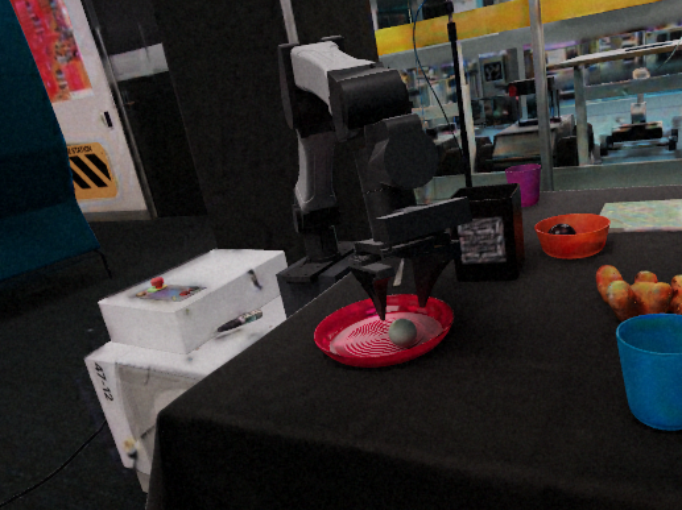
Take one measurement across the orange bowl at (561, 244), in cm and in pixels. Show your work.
True size ≈ 10.3 cm
Edges: (538, 235), (606, 235)
Size in pixels = 606 - 538 = 68 px
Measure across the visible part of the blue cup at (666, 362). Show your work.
True size ≈ 10.2 cm
Edges: (666, 313), (666, 429)
Size in pixels = 429 - 313 = 116 px
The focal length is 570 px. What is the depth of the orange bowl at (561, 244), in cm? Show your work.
Distance = focal length · true size / size in pixels = 570 · 10.3 / 68 = 86.3 cm
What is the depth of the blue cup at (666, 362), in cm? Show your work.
Distance = focal length · true size / size in pixels = 570 · 10.2 / 116 = 50.1 cm
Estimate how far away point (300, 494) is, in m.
0.578
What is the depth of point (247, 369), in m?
0.737
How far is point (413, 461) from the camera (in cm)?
51.0
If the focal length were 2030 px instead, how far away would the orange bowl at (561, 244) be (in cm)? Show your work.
Distance = focal length · true size / size in pixels = 2030 · 10.3 / 68 = 307.5 cm
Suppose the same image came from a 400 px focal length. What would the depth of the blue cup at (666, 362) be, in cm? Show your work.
Distance = focal length · true size / size in pixels = 400 · 10.2 / 116 = 35.2 cm
